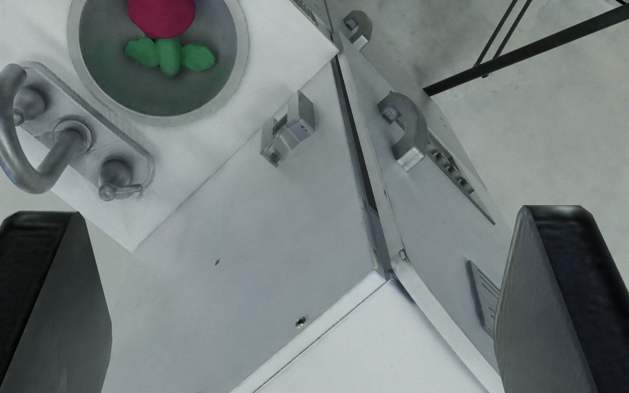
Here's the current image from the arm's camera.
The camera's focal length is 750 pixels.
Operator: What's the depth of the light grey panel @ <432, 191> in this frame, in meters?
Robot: The depth is 0.545 m.
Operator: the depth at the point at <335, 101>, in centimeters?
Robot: About 60.3 cm.
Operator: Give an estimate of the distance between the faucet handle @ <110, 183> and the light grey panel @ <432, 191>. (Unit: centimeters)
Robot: They're about 30.9 cm apart.
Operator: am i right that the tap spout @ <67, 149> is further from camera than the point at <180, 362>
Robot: Yes.
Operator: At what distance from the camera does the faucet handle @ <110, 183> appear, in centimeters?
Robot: Approximately 68.9 cm.
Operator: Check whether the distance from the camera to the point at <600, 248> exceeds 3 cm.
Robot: Yes.
